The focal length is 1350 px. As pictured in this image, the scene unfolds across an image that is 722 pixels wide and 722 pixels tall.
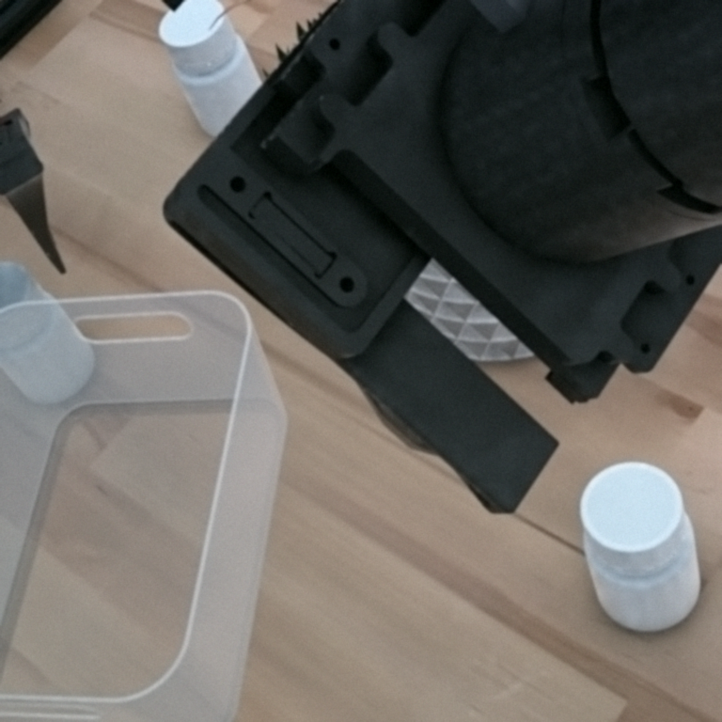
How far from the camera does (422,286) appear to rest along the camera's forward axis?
1.991 feet

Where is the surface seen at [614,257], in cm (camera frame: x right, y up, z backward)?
(5.3, 2.2, -28.2)

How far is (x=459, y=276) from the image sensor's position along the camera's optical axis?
275 millimetres

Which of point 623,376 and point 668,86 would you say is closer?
point 668,86

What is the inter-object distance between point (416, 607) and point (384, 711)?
0.047 m

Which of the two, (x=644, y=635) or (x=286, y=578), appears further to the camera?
(x=286, y=578)

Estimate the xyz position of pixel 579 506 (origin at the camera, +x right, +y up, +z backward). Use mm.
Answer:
(96, -64, -591)

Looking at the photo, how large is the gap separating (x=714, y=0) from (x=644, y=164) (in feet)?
0.118

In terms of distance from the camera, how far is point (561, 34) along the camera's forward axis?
0.228 meters

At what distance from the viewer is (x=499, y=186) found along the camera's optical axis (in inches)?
10.10

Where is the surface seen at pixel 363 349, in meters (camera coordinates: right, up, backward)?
(0.000, 0.002, -0.275)

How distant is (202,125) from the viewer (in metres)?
0.781

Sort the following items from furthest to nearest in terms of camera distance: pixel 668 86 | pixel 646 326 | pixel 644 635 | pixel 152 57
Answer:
pixel 152 57 > pixel 644 635 > pixel 646 326 > pixel 668 86

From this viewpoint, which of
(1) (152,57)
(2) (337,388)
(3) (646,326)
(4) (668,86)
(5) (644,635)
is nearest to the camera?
(4) (668,86)

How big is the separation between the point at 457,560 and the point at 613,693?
0.296 ft

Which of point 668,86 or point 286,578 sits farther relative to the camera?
point 286,578

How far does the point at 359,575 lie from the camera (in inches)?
23.64

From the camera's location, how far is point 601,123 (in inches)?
8.85

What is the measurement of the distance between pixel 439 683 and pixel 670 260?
31.2cm

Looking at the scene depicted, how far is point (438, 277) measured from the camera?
1.940 feet

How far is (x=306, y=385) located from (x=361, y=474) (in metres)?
0.061

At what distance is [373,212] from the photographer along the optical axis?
28.1 cm

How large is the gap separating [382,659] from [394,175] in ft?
1.158
